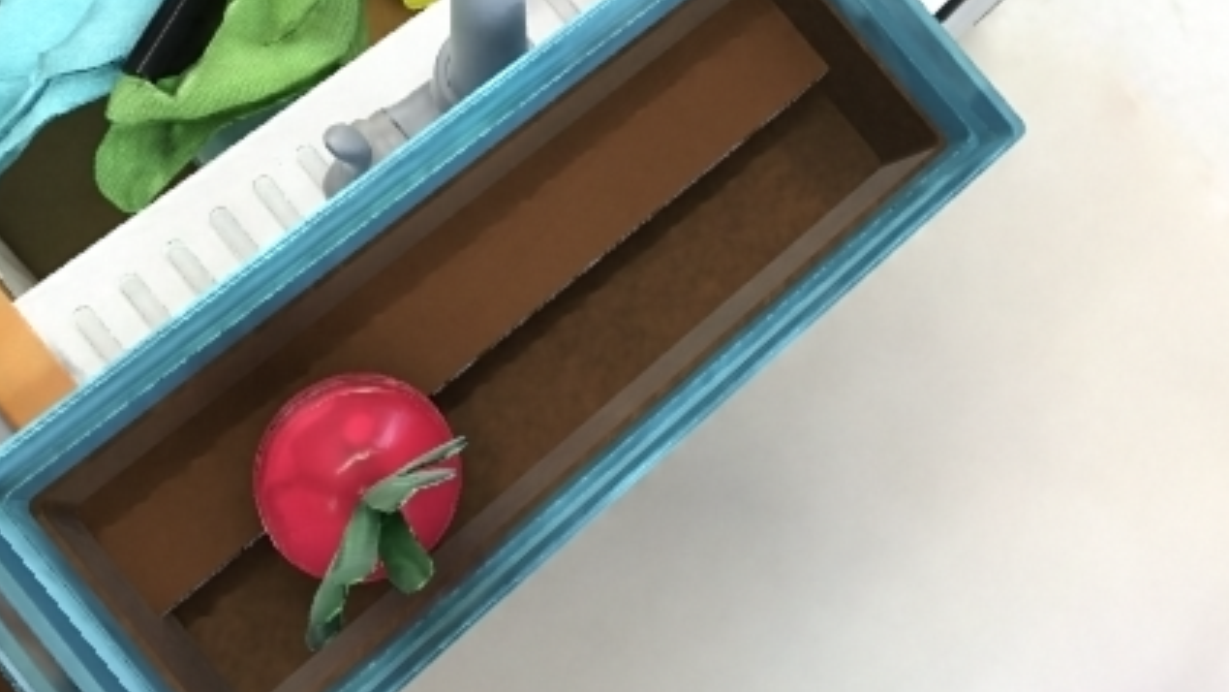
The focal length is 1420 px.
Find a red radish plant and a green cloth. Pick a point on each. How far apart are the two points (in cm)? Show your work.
Red radish plant: pixel (376, 472), depth ~ 33.1 cm
Green cloth: pixel (245, 18), depth ~ 53.8 cm
Gap across the image ~ 16.2 cm
Depth gap = 53.8 - 33.1 = 20.7 cm
Total distance = sqrt(gap across the image**2 + depth gap**2) = sqrt(16.2**2 + 20.7**2) = 26.3 cm
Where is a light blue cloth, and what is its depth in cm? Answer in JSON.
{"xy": [15, 53], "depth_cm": 55.4}
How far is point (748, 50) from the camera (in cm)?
42.6
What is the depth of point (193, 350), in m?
0.34
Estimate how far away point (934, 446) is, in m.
1.12
